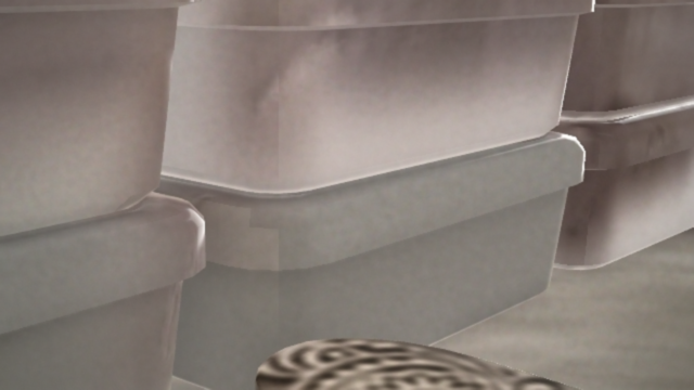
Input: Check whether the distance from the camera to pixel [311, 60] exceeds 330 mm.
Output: no
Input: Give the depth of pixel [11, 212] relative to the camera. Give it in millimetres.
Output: 159 mm
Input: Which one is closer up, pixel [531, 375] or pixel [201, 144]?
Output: pixel [531, 375]
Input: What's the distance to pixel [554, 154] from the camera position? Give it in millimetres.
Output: 267 mm
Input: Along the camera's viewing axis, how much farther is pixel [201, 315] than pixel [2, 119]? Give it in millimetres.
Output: 59 mm
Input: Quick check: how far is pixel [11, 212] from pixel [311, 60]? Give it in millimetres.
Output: 63 mm
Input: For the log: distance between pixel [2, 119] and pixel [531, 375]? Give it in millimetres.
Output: 85 mm
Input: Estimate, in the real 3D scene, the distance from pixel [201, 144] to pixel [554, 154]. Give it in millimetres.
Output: 101 mm
